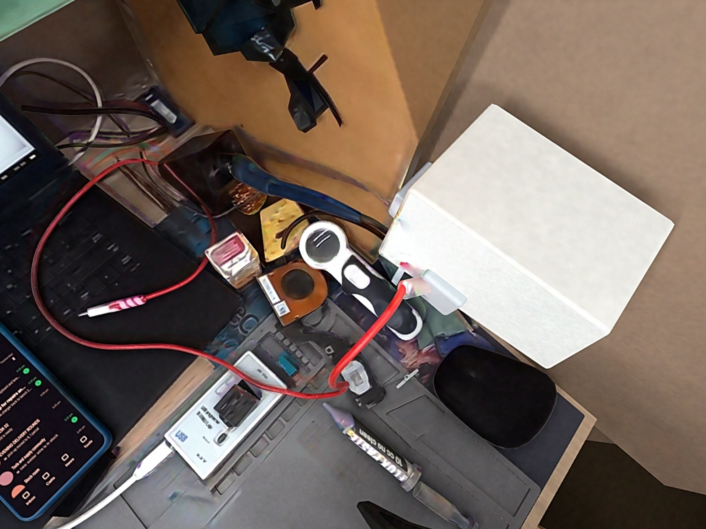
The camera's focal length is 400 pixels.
(1) How far off is the thin brown strips at (123,167) from the white chip programmer at (201,433)?
(a) 28.3cm
(b) 46.0cm
(c) 17.4cm
Solution: (a)
(2) For the blue soldering iron at (244,168) and the point at (630,509), which is farther from the camera?
(a) the blue soldering iron at (244,168)
(b) the point at (630,509)
Solution: (b)
(3) Can you estimate how far the small box at (242,265) is from the black computer mouse at (516,400)?
(a) 27.6cm
(b) 14.3cm
(c) 7.4cm
Solution: (a)
(4) is the black computer mouse at (516,400) closer than 81cm to the camera
(a) No
(b) Yes
Solution: (b)
